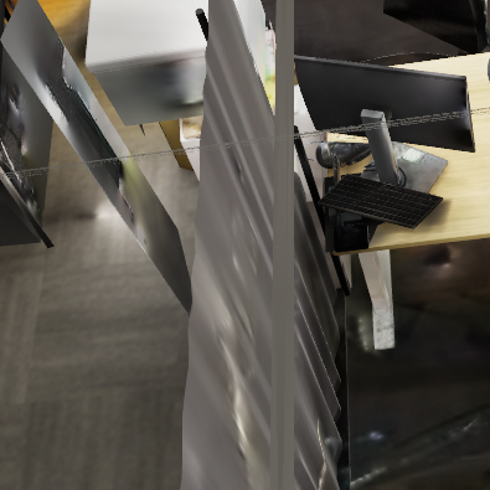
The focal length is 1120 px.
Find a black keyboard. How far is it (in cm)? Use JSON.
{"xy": [409, 206], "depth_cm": 351.7}
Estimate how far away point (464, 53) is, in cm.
437.4
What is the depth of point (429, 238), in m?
3.477
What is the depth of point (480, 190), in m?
3.540
